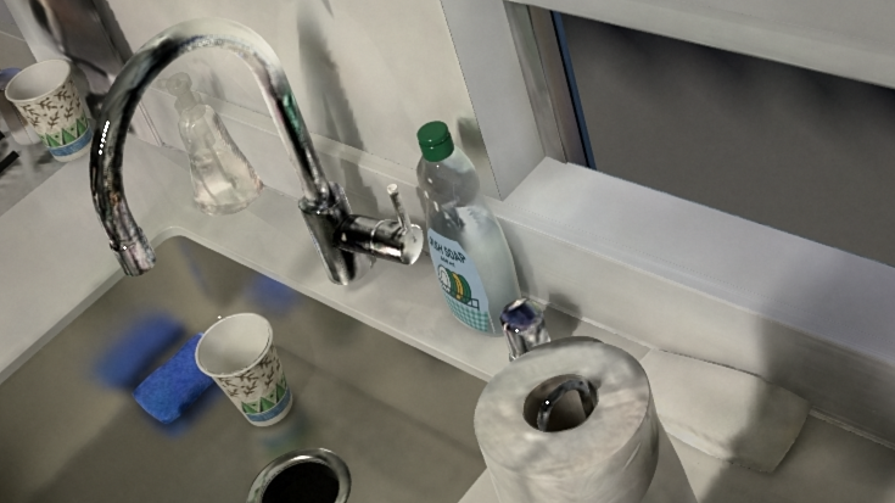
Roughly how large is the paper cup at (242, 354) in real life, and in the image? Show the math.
Physical size ≈ 12.9 cm
Opposite edges: (214, 324), (291, 406)
Size in the image = √((291 − 214)² + (406 − 324)²) = 112 px
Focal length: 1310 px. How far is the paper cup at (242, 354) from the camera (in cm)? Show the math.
Depth = focal length × physical size / size in the image = 1310 × 12.9 / 112 = 150.9 cm
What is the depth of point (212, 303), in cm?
162.8
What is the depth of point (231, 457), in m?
1.463
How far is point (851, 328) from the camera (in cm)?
102.7
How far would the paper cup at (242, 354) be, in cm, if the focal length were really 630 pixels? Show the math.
Depth = focal length × physical size / size in the image = 630 × 12.9 / 112 = 72.6 cm
